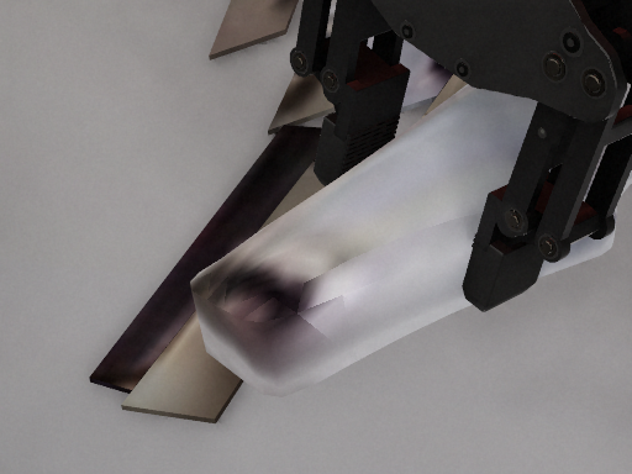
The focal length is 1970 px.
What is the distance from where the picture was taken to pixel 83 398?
49.8 cm

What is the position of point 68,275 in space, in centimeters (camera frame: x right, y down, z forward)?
(-6.6, 1.0, 52.5)

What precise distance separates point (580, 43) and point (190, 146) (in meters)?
0.19

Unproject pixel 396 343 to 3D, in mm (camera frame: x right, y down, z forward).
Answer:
(21, 27, 504)

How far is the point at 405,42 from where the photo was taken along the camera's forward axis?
22.54 inches

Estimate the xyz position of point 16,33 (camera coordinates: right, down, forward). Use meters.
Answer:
(-0.089, -0.061, 0.587)

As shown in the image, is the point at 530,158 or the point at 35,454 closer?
the point at 530,158

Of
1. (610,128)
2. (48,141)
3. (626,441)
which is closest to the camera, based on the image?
(610,128)

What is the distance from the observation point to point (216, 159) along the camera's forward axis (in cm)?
54.9

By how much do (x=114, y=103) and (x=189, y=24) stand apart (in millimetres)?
38

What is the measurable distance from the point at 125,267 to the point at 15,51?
0.306ft

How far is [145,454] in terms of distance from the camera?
48.5 centimetres

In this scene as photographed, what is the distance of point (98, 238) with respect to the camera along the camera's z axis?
1.747ft

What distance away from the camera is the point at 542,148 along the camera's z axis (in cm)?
40.9

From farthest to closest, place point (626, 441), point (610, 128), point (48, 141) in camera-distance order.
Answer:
point (48, 141), point (626, 441), point (610, 128)

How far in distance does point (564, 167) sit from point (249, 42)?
7.46 inches

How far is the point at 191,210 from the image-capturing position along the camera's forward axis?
1.763ft

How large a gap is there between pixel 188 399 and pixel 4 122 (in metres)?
0.12

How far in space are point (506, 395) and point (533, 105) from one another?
0.07 meters

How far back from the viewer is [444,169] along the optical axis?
44.3 centimetres

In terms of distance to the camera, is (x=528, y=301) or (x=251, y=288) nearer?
(x=251, y=288)

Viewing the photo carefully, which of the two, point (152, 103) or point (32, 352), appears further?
point (152, 103)

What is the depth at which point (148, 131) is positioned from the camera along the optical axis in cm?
55.8
